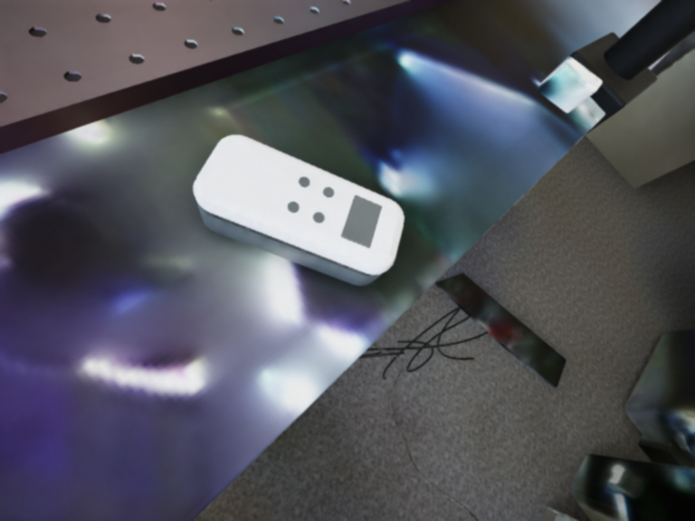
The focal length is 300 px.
**Question:** Which has the larger depth value, the white remote control @ <334, 236> or the surface at <258, 55>?
**Answer:** the surface at <258, 55>

**Question:** Tell me the distance between the camera and the surface at <658, 16>.
**Answer:** 21.9 cm

**Question:** Give me the depth of the surface at <442, 304>.
**Answer:** 100.7 cm

**Question:** Any idea how far the white remote control @ <334, 236> is from the surface at <236, 312>?
**Answer:** 4.9 cm

**Question:** What's the spatial distance between the surface at <4, 297> and the surface at <258, 55>?
**Answer:** 14.9 cm

**Question:** From this vantage point, how far off is the surface at <20, 399>?
**Answer:** 9.4 cm

**Question:** What is the depth value of the surface at <132, 223>?
**Answer:** 12.0 cm

